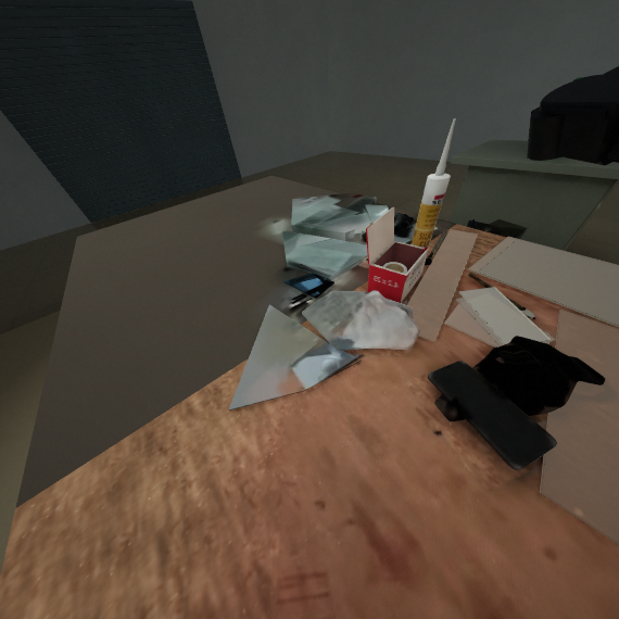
camera depth of the large flat beige sheet at (613, 302): 476 mm
camera depth of the long flat beige strip at (433, 299): 535 mm
camera depth of the dark phone at (490, 406): 340 mm
camera depth of the grey triangular pane at (275, 367): 446 mm
